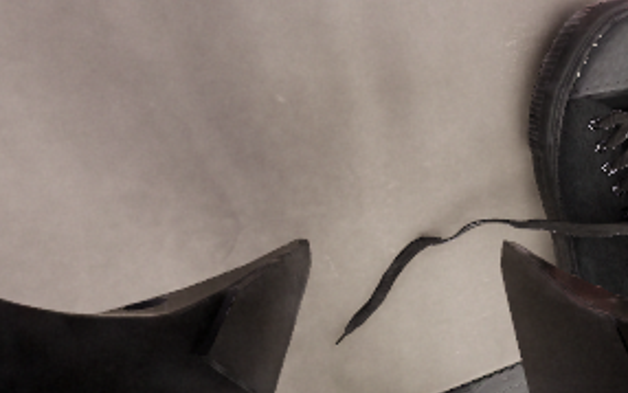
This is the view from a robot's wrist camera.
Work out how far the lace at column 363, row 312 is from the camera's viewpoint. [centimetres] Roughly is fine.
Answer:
~27 centimetres
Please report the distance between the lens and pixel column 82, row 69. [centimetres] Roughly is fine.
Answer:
~22 centimetres
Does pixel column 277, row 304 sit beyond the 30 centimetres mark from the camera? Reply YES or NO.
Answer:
NO
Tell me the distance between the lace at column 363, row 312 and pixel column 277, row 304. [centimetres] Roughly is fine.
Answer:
~17 centimetres
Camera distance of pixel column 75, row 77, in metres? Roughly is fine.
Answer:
~0.22 metres
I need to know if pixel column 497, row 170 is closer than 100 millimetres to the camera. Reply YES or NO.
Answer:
NO
